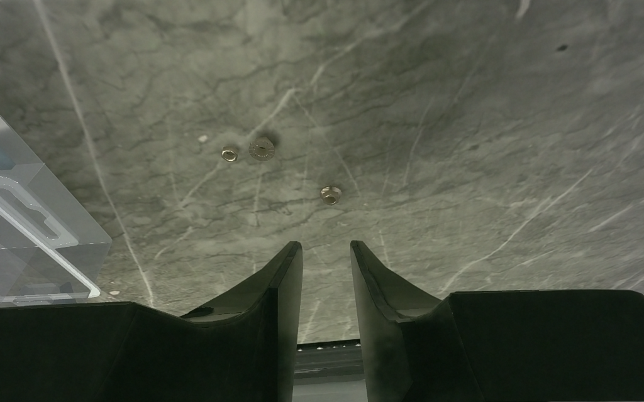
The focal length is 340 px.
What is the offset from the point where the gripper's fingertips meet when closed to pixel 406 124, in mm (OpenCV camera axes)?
(35, -49, 1)

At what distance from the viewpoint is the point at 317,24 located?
0.114m

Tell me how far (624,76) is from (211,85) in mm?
160

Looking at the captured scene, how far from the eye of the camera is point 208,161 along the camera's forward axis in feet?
0.519

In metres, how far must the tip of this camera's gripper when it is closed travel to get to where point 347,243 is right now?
0.067

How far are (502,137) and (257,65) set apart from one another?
110 mm

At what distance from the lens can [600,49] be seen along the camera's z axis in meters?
0.123

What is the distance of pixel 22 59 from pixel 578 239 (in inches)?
11.51

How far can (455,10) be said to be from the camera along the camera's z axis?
4.41 inches

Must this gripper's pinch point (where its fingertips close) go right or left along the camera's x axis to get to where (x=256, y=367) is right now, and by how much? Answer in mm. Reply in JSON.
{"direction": "left", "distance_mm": 17}

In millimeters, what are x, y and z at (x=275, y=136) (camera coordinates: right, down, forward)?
(-20, -28, 148)

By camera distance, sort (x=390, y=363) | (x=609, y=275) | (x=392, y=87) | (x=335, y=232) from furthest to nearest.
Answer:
(x=609, y=275), (x=335, y=232), (x=392, y=87), (x=390, y=363)

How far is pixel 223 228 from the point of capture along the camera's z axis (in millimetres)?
195

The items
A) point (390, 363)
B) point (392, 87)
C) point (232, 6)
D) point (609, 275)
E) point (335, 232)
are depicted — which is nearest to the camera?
point (390, 363)

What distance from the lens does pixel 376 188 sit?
173 millimetres

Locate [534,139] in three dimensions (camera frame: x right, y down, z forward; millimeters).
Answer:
(96, -28, 152)

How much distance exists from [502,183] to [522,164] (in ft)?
0.044

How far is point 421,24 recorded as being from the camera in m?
0.115

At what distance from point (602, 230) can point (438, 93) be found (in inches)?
6.06

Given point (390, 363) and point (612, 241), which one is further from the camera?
point (612, 241)

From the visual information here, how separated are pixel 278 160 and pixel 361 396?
45.6 cm

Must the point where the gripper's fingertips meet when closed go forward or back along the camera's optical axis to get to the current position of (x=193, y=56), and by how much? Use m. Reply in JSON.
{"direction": "back", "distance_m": 0.022}

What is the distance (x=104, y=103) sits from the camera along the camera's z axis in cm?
13.5

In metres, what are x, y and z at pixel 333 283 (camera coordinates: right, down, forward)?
(0.008, 0.060, 0.245)

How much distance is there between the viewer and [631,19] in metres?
0.115

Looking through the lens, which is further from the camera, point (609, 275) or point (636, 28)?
point (609, 275)
